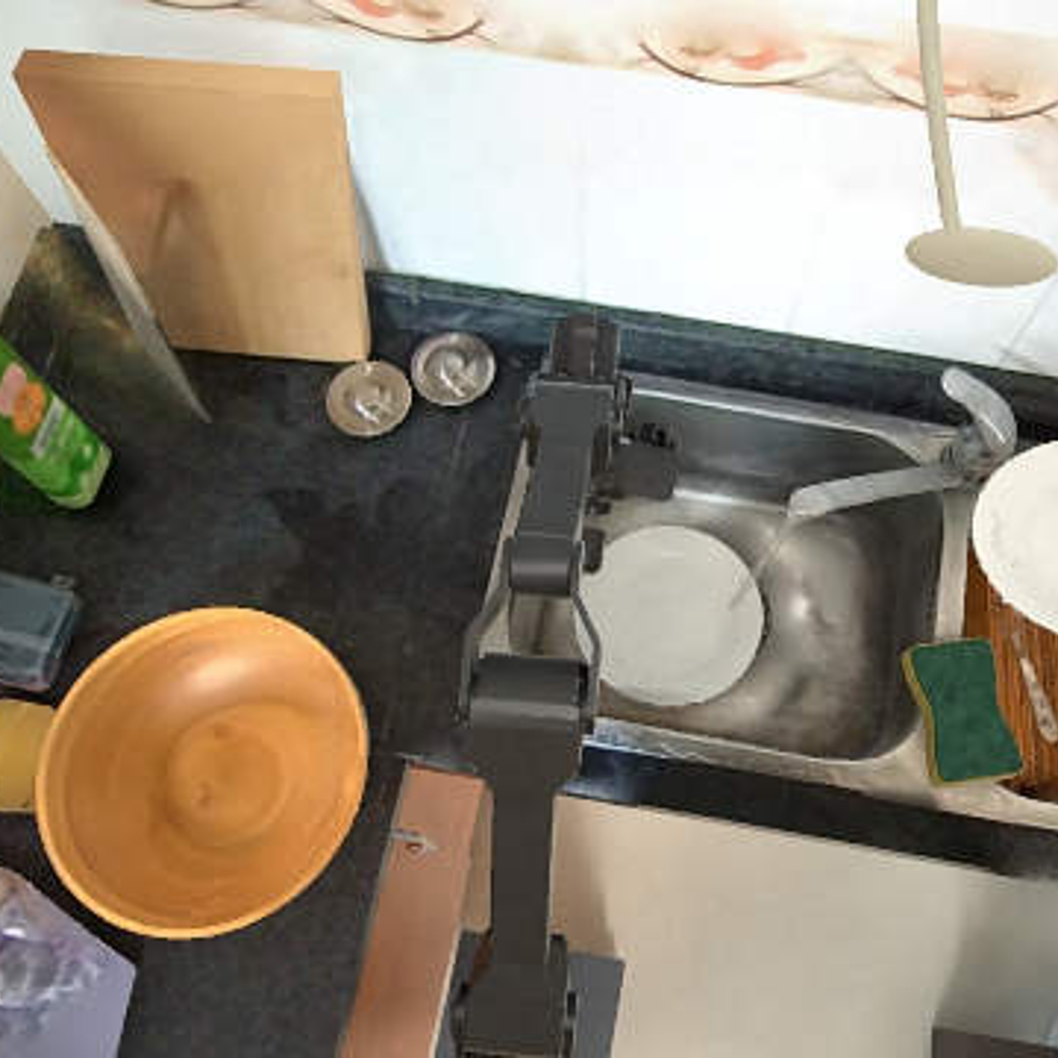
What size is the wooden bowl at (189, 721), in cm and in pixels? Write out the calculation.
Physical size ≈ 26.0 cm
Edges: (92, 664), (309, 881)
Size in the image = √((309 - 92)² + (881 - 664)²) = 307 px
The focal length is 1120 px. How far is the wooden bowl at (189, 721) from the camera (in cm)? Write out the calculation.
Depth = focal length × physical size / size in the image = 1120 × 26.0 / 307 = 94.9 cm
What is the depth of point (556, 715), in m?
0.66
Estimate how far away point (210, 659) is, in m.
0.96
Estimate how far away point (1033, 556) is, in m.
0.90
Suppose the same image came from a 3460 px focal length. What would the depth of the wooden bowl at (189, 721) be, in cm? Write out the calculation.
Depth = focal length × physical size / size in the image = 3460 × 26.0 / 307 = 293.0 cm
